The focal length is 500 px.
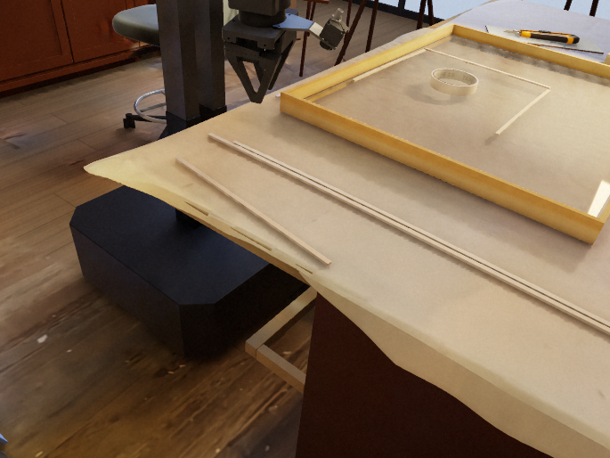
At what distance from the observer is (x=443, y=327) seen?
444 mm

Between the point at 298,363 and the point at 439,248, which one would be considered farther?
the point at 298,363

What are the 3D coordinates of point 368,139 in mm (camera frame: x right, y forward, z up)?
(87, 687, 123)

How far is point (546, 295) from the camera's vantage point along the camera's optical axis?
48.3 centimetres

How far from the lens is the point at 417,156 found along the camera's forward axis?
650mm

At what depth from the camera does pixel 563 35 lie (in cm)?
117.2

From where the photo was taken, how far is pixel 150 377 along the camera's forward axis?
1.351 metres

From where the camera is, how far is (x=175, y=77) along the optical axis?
1228 mm

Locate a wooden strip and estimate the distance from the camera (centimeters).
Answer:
[294,238], 52.0 centimeters

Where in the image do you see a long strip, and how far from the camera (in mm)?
(426, 241), 536 mm

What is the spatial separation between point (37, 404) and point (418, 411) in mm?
1007

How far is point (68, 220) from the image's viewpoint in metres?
1.851

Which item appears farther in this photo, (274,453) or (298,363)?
(298,363)

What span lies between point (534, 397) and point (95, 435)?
3.712 feet

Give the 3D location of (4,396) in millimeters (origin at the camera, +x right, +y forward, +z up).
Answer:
(-770, 1273, -427)

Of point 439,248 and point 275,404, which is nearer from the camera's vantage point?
point 439,248

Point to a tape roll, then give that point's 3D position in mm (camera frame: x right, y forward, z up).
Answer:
(460, 75), at (279, 899, 275)

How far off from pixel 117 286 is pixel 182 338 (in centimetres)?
27.6

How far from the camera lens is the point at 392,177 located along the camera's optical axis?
2.102ft

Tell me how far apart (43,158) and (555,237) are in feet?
7.115
